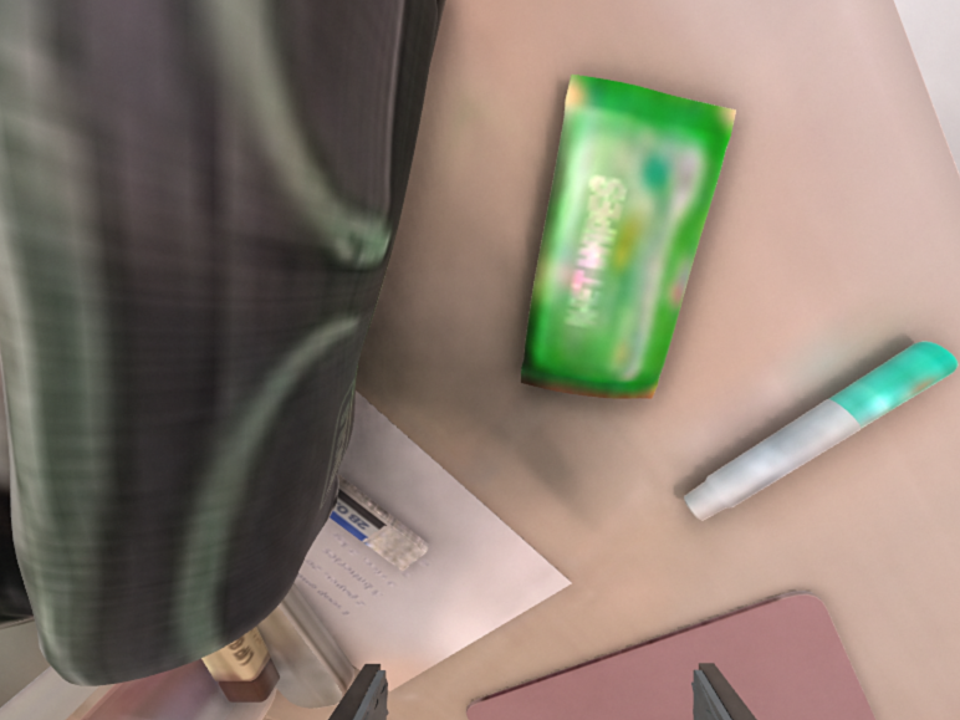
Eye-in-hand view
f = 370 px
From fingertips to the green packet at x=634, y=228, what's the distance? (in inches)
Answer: The fingertips are 5.5 inches from the green packet at x=634, y=228.
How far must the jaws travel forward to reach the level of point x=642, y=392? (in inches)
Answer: Roughly 1.5 inches ahead of the tips.
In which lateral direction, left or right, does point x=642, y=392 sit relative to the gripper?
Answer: That's right.
